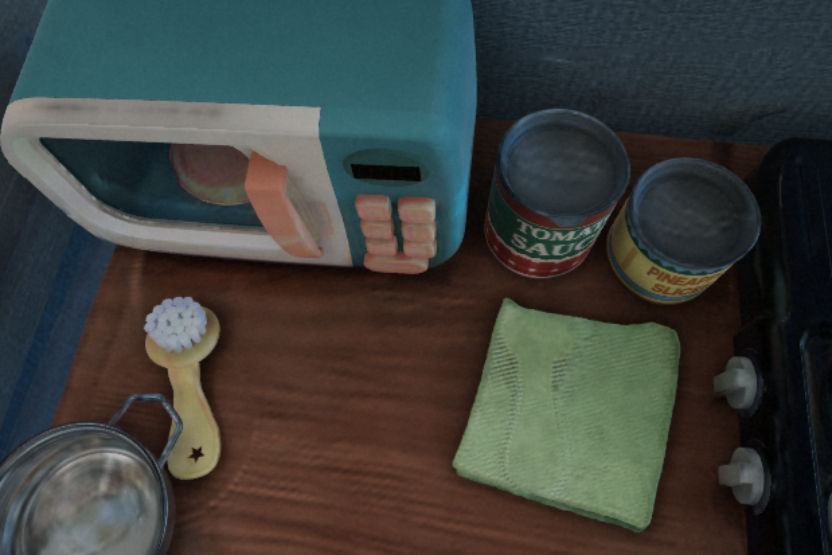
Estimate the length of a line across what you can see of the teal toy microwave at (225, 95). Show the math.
Physical span ≈ 20.1 cm
Edge pixels: (18, 78), (475, 116)
Span in pixels = sqrt((475 - 18)^2 + (116 - 78)^2) = 459 px
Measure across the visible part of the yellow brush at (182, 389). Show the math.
Physical span ≈ 9.9 cm
Edge pixels: (182, 297), (182, 479)
Span in pixels = 479 - 297 = 182 px
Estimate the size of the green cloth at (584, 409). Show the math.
Physical span ≈ 10.4 cm
Edge pixels: (481, 378), (667, 434)
Span in pixels = sqrt((667 - 481)^2 + (434 - 378)^2) = 194 px
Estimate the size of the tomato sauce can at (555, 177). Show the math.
Physical span ≈ 10.0 cm
Edge pixels: (504, 264), (591, 117)
Span in pixels = sqrt((591 - 504)^2 + (264 - 117)^2) = 171 px
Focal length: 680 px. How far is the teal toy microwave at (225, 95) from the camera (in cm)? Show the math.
Distance = focal length * physical span / span in pixels = 680 * 20.1 / 459 = 29.8 cm
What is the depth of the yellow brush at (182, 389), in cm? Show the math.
Distance = focal length * physical span / span in pixels = 680 * 9.9 / 182 = 37.0 cm
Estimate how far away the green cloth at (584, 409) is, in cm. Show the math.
Distance = focal length * physical span / span in pixels = 680 * 10.4 / 194 = 36.5 cm
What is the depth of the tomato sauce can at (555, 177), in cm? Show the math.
Distance = focal length * physical span / span in pixels = 680 * 10.0 / 171 = 39.8 cm
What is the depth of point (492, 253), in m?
0.420
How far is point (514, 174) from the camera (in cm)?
35.8
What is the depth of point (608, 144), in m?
0.361
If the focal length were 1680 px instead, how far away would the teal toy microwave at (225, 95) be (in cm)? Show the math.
Distance = focal length * physical span / span in pixels = 1680 * 20.1 / 459 = 73.6 cm
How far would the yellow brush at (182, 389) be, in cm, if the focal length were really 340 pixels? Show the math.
Distance = focal length * physical span / span in pixels = 340 * 9.9 / 182 = 18.5 cm
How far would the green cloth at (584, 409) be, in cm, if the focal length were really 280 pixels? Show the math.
Distance = focal length * physical span / span in pixels = 280 * 10.4 / 194 = 15.0 cm
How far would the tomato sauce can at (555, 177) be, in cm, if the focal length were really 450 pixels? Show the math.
Distance = focal length * physical span / span in pixels = 450 * 10.0 / 171 = 26.3 cm
